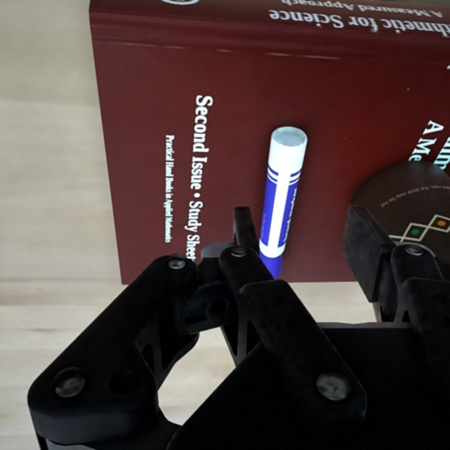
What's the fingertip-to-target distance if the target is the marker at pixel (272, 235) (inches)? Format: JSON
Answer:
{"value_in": 3.5}
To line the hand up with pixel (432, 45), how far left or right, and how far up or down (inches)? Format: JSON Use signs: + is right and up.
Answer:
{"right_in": 2.7, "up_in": 2.6}
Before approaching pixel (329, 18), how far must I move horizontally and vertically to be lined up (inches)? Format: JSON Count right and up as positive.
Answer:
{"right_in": 0.8, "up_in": 3.1}
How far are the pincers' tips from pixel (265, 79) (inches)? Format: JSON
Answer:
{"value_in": 3.1}
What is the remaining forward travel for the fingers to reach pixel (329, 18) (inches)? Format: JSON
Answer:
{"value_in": 2.3}
